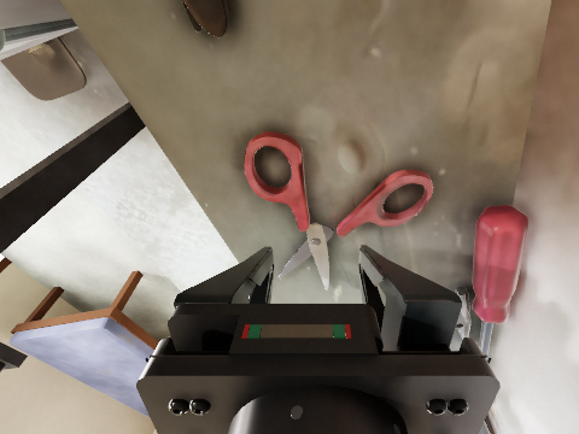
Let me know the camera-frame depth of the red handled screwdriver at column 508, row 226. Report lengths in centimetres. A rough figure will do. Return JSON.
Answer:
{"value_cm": 14}
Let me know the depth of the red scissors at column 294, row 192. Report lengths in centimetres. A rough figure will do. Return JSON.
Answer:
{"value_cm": 16}
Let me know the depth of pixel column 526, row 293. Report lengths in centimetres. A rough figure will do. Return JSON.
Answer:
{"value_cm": 17}
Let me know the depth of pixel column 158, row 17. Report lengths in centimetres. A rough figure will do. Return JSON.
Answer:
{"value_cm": 12}
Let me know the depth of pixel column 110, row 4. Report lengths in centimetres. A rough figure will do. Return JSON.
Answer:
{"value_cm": 12}
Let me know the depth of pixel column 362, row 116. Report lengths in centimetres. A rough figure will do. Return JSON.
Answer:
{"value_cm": 14}
